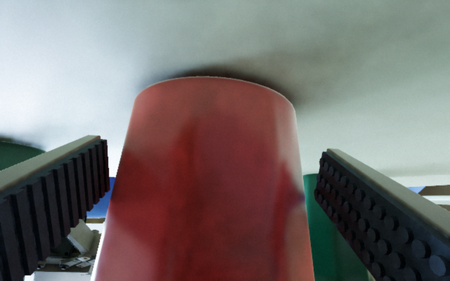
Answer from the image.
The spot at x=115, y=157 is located eighteen centimetres from the end effector's fingertips.
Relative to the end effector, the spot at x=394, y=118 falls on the right.
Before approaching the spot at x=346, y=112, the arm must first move six centimetres right and two centimetres up.
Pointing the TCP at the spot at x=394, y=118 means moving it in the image up.
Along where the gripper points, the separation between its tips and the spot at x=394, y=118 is one centimetre.
